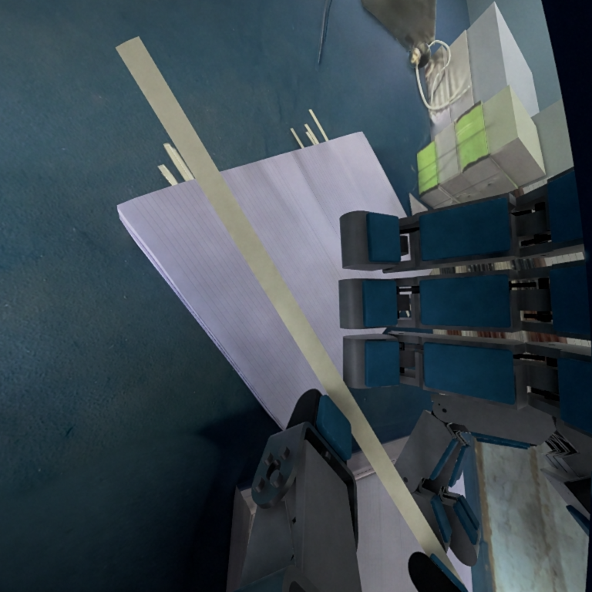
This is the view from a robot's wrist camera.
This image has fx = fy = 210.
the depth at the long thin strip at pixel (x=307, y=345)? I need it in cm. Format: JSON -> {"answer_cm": 10.0}
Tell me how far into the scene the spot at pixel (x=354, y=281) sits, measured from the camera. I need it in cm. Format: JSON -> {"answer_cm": 9.8}
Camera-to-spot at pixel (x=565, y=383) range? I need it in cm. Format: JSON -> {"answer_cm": 7.1}
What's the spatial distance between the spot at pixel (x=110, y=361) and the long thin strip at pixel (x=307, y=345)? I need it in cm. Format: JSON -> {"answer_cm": 33.9}
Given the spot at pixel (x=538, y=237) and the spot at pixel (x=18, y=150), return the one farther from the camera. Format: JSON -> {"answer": "spot at pixel (x=18, y=150)"}
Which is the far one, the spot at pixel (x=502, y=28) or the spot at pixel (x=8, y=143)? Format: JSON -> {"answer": "spot at pixel (x=502, y=28)"}
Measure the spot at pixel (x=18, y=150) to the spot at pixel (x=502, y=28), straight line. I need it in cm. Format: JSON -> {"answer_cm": 150.2}
